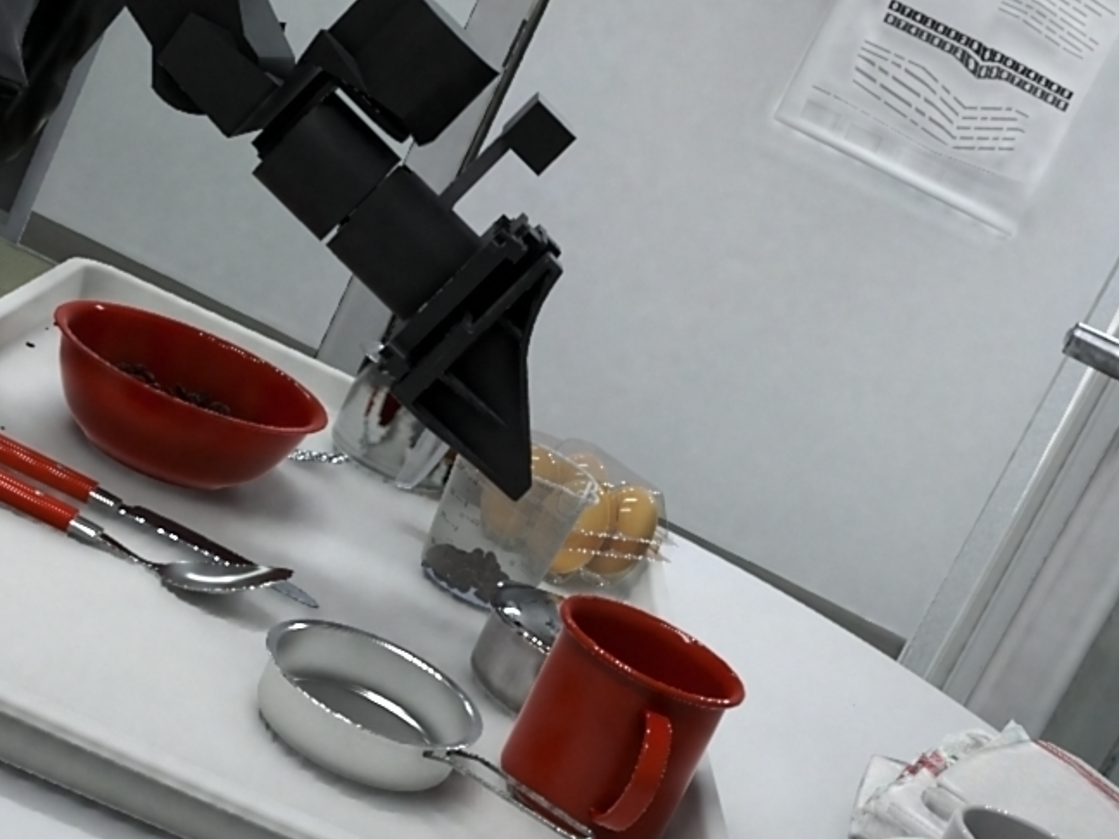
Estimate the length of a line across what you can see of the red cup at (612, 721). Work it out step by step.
Real size ≈ 8.0 cm
Edge pixels: (537, 676), (695, 771)
Size in pixels = √((695 - 537)² + (771 - 676)²) = 184 px
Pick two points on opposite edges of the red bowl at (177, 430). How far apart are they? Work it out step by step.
Real size ≈ 13.5 cm
Edge pixels: (58, 357), (293, 450)
Size in pixels = √((293 - 58)² + (450 - 357)²) = 253 px
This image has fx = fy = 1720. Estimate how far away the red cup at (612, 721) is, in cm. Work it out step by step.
Depth = focal length × real size / size in pixels = 1720 × 8.0 / 184 = 74.8 cm
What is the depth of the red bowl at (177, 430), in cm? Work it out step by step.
Depth = focal length × real size / size in pixels = 1720 × 13.5 / 253 = 91.8 cm
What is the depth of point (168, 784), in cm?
59.3
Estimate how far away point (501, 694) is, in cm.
84.1
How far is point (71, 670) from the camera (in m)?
0.686
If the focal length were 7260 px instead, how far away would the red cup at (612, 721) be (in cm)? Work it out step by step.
Depth = focal length × real size / size in pixels = 7260 × 8.0 / 184 = 315.7 cm
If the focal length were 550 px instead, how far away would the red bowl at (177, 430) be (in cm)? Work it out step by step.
Depth = focal length × real size / size in pixels = 550 × 13.5 / 253 = 29.3 cm
